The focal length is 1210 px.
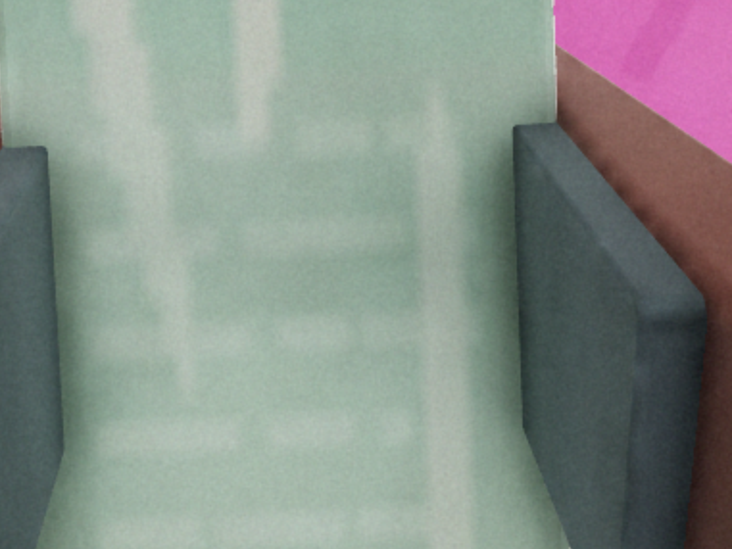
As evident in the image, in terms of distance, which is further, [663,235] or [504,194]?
[504,194]

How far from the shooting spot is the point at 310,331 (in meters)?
0.08

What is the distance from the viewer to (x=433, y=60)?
0.265ft

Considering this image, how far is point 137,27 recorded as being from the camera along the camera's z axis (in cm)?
7.9

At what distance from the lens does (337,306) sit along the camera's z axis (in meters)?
0.08

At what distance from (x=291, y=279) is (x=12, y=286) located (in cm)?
2.0

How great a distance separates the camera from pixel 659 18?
0.15 m

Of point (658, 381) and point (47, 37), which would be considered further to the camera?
point (47, 37)

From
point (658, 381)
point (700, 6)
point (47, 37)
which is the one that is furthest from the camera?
point (700, 6)

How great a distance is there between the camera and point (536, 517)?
83mm

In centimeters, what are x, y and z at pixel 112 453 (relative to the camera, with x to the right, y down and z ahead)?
(-1.7, 1.2, 8.1)

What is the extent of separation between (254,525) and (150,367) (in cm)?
1.3

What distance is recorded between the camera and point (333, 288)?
0.266 feet

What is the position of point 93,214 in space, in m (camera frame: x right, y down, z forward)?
(-0.018, -0.004, 0.080)

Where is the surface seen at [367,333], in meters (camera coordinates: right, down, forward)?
(0.000, 0.004, 0.081)

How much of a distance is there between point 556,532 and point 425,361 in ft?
0.05

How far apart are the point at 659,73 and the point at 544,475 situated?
0.293 ft

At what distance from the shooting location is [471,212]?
0.267 feet

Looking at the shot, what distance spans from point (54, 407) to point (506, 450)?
0.03 m

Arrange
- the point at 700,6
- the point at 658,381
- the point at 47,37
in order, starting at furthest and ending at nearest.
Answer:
the point at 700,6 → the point at 47,37 → the point at 658,381

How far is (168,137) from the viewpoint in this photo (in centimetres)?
8.0
